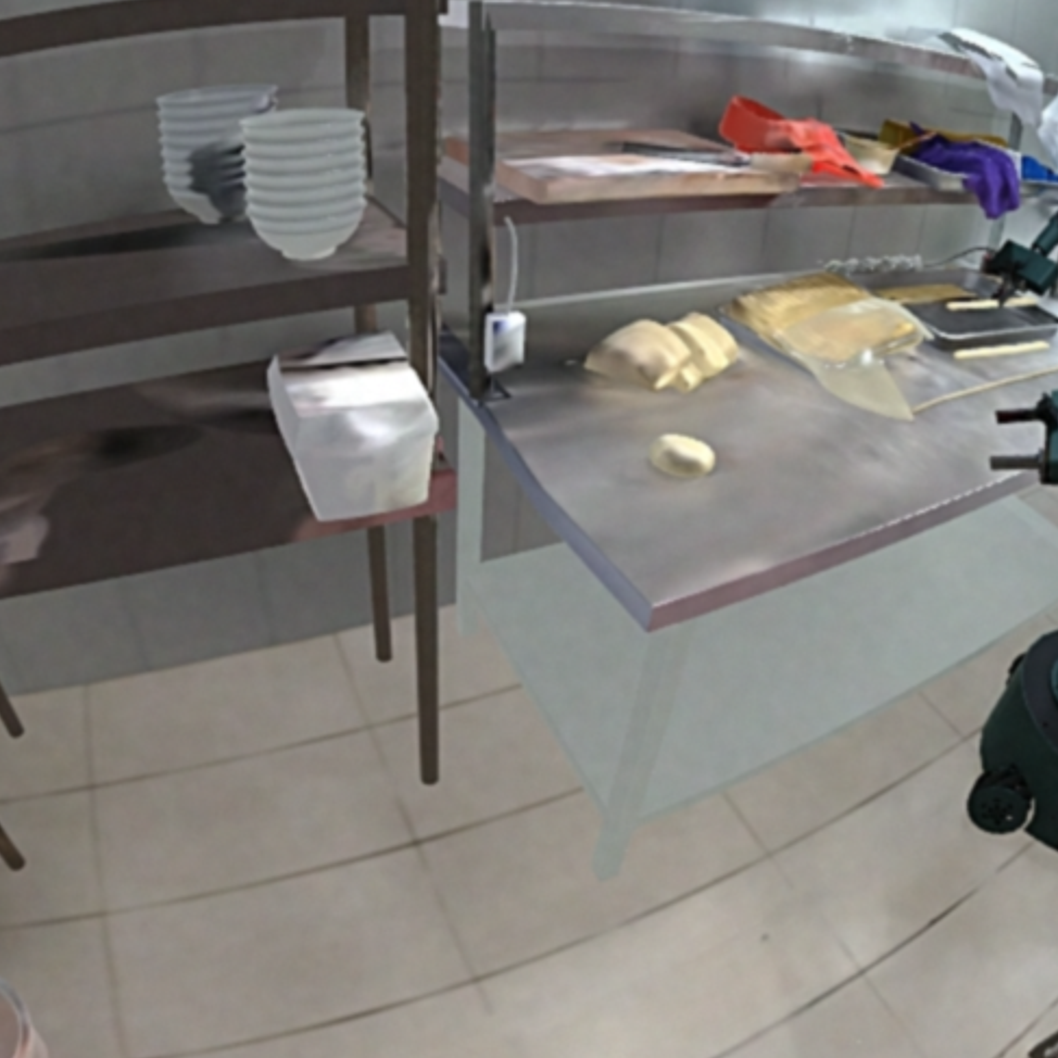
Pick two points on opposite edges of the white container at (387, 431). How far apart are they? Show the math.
True size ≈ 17.8 cm
Edge pixels: (287, 443), (432, 407)
Apparent size = √((432 - 287)² + (443 - 407)²) = 149 px
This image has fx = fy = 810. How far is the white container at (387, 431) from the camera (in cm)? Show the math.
Distance from the camera = focal length × true size / apparent size = 810 × 17.8 / 149 = 96.8 cm
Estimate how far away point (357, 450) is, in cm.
94.2
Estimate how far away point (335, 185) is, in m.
0.91
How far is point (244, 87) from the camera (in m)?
1.14
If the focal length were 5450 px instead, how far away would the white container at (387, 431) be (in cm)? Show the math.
Distance from the camera = focal length × true size / apparent size = 5450 × 17.8 / 149 = 651.1 cm
